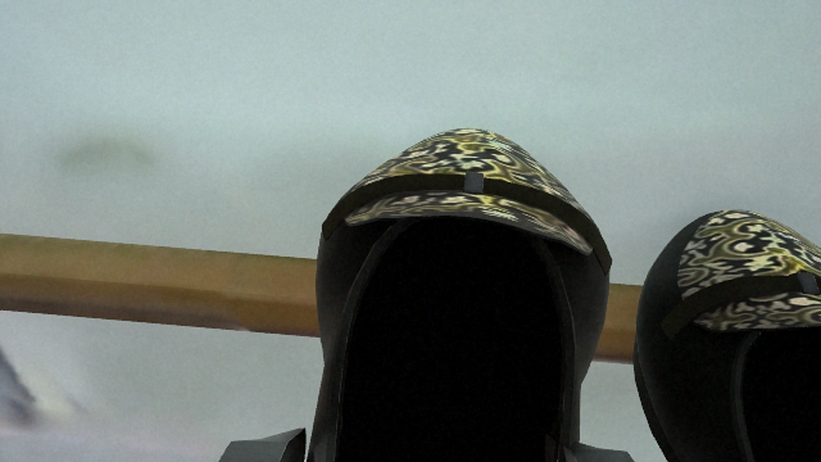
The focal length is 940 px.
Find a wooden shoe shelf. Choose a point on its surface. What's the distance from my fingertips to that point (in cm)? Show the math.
Where the fingertips would meet: at (425, 441), depth ~ 23.2 cm
Wooden shoe shelf: at (40, 281), depth ~ 38.1 cm
Forward = object depth - fingertip depth = 38.1 - 23.2 = 14.9 cm
Right of the fingertips ~ -15.3 cm
Down from the fingertips ~ -3.1 cm
Total distance = sqrt(forward**2 + right**2 + down**2) = sqrt(14.9**2 + (-15.3)**2 + (-3.1)**2) = 21.6 cm
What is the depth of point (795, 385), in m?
0.327
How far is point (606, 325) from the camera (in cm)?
36.7
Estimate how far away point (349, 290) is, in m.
0.240
